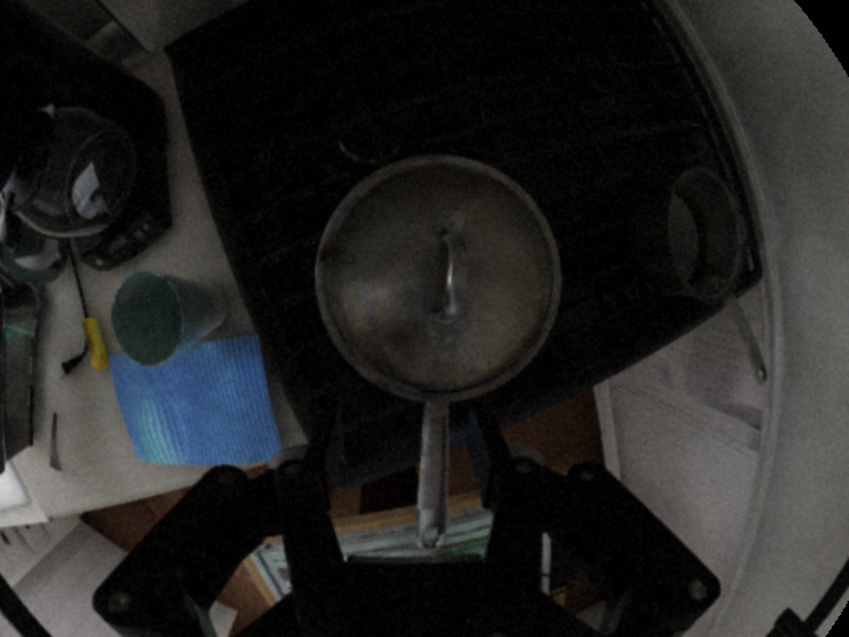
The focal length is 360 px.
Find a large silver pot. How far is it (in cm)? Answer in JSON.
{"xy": [426, 512], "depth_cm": 29.3}
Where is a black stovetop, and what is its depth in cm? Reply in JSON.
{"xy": [215, 184], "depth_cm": 34.1}
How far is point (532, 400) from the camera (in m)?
0.392
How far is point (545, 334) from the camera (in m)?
0.275
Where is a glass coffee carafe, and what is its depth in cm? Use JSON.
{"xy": [41, 198], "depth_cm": 20.8}
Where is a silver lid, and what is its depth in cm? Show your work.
Location: (438, 278)
Edges: (438, 155), (438, 403)
Size in the image = 403 − 155 = 248 px
Real size ≈ 19.4 cm
Distance from the camera = focal length × real size ÷ size in the image = 360 × 19.4 ÷ 248 = 28.2 cm
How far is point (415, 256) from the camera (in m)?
0.262
